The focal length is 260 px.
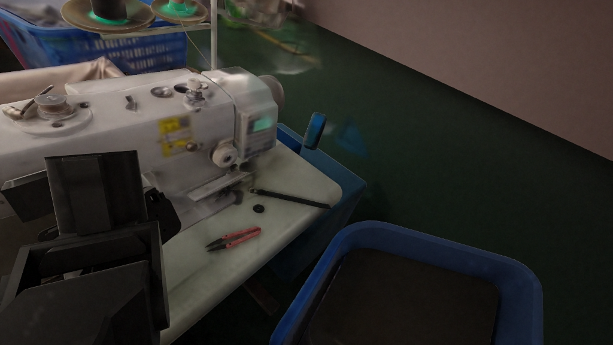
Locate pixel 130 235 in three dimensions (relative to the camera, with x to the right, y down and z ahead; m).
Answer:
(-0.123, 0.044, 0.179)

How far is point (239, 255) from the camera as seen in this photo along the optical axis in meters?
0.459

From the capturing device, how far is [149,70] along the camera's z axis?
1329 mm

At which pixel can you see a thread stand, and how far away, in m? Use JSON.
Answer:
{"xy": [144, 16], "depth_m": 0.486}

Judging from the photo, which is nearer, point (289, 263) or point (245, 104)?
point (245, 104)

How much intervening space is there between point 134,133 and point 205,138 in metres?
0.103

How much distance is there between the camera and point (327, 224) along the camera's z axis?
3.534ft

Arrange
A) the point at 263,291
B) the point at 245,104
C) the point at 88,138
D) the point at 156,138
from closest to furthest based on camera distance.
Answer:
the point at 88,138, the point at 156,138, the point at 245,104, the point at 263,291

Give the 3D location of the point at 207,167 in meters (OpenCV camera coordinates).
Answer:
(-0.176, -0.009, 0.457)

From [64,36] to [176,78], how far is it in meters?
0.915

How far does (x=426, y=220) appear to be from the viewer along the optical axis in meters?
1.744

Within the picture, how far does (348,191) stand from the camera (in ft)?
3.758

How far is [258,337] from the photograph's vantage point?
40.07 inches

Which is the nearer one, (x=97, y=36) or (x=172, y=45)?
(x=97, y=36)

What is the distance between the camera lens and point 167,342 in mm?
370

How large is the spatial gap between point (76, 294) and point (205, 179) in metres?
0.346

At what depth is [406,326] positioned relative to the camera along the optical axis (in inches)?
20.73

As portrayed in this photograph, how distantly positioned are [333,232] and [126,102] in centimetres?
109.7

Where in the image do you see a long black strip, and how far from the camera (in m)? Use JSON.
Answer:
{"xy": [324, 206], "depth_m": 0.596}

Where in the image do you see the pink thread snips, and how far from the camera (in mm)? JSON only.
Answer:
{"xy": [255, 229], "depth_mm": 497}
